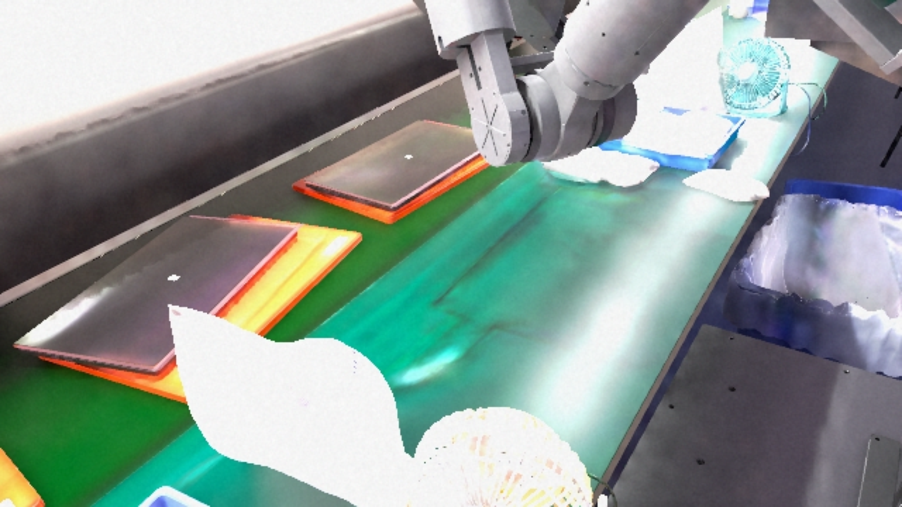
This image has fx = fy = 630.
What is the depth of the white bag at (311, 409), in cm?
49.8
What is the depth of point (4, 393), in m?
0.769
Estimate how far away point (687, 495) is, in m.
0.948
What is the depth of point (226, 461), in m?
0.644
